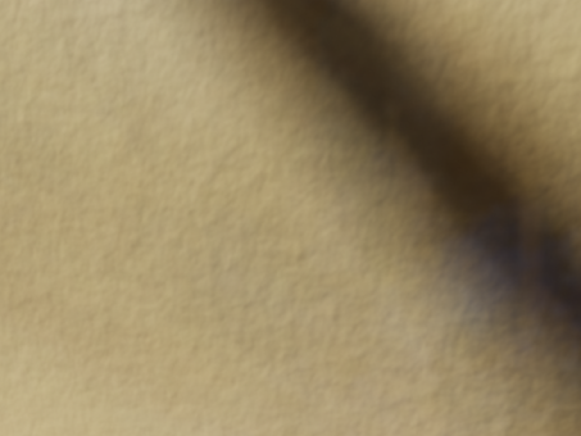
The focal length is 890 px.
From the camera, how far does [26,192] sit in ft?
0.709

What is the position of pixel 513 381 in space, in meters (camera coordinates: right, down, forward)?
(0.047, 0.034, 0.184)

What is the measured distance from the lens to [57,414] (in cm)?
23.2

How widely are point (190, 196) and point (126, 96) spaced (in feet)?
0.086

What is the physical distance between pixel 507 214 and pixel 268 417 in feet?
0.245

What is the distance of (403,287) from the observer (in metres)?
0.187

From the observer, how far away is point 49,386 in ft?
0.757

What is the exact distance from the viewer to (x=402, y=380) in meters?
0.193

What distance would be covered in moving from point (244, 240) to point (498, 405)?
0.065 m

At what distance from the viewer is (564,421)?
183 millimetres

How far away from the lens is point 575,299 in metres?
0.175

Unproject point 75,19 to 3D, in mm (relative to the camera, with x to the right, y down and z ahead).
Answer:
(-47, -44, 199)

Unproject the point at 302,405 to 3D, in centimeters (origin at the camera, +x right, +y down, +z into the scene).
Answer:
(0.3, 4.3, 20.4)

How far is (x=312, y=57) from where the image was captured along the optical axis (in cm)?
18.2

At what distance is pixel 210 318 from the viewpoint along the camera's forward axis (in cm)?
20.6

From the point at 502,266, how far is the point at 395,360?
32mm
